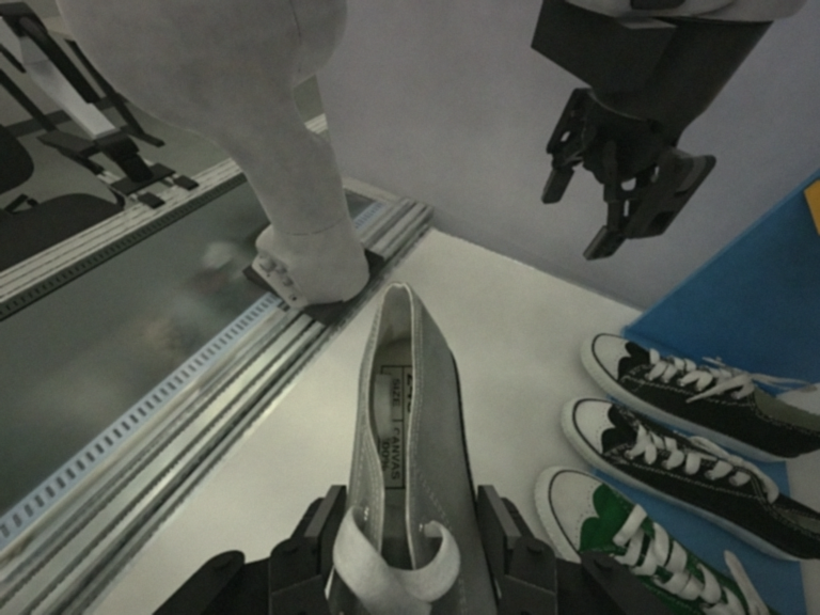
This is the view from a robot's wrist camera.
In order to align with the black shoe near (735, 415), should the arm translate left or right? Answer: right
How far forward of the tool tip is the black shoe near (735, 415), along the tool axis? Answer: 0.204m
